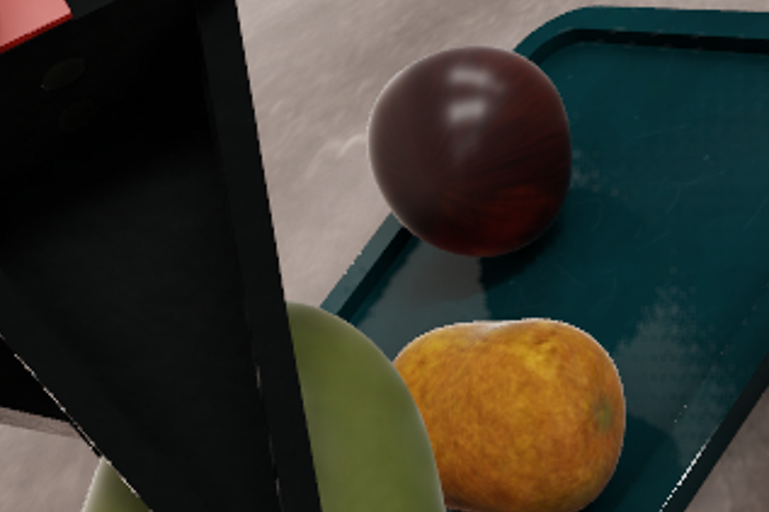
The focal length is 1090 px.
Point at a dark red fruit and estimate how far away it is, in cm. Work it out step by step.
Pixel: (452, 137)
Opposite edges: (469, 46), (469, 256)
Span in the image = 256 - 46 = 210 px
Physical span ≈ 6.3 cm
Depth = focal length * physical span / span in the image = 1090 * 6.3 / 210 = 32.7 cm
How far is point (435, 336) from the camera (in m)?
0.299
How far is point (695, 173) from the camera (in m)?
0.331
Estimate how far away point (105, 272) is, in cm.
14.6
